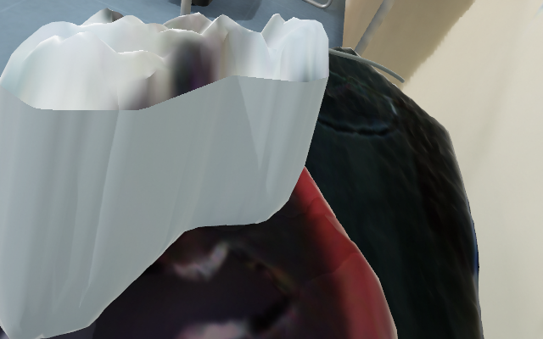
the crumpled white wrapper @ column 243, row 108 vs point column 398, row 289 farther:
Point column 398, row 289
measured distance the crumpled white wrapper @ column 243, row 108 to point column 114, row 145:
43 mm
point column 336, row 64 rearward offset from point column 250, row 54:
286 mm
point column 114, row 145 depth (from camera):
60 mm
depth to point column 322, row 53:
103 mm
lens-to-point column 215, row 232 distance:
135 mm
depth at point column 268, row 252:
129 mm
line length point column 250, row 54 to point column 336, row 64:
318 mm
